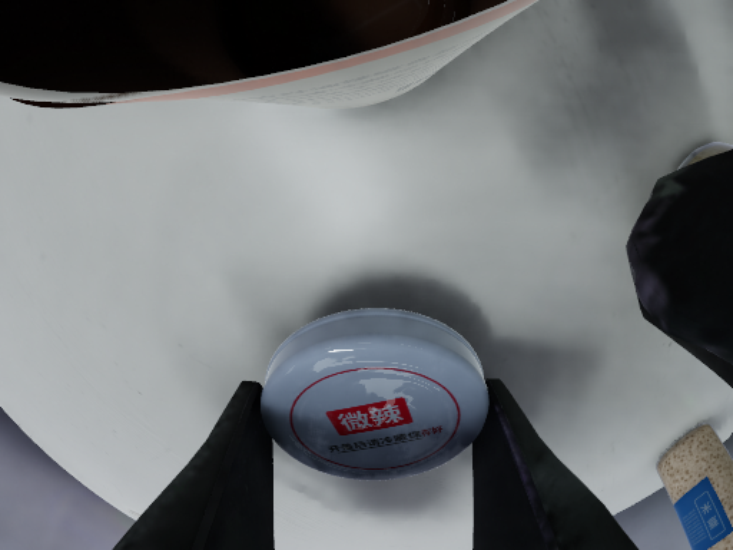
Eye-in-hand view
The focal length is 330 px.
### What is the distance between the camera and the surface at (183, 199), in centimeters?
~9 centimeters

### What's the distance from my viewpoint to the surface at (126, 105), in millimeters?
~71 millimeters

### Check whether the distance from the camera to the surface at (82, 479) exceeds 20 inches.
nope

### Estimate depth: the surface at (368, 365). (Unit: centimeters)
~7 centimeters

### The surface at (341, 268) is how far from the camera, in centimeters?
~9 centimeters

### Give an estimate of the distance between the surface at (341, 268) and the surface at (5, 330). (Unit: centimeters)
~24 centimeters

